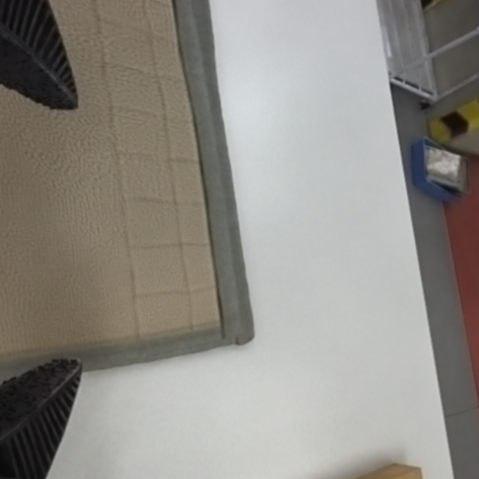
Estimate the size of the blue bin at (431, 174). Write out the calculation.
Real size ≈ 29.2 cm
Opposite edges: (411, 157), (469, 186)
Size in the image = √((469 − 411)² + (186 − 157)²) = 65 px
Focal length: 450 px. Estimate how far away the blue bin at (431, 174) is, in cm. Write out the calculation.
Distance = focal length × real size ÷ size in the image = 450 × 29.2 ÷ 65 = 202.2 cm
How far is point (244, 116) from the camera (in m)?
0.344
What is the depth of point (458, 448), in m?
1.808
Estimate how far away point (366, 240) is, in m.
0.406
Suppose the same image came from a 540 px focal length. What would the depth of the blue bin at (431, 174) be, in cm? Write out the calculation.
Distance = focal length × real size ÷ size in the image = 540 × 29.2 ÷ 65 = 242.6 cm
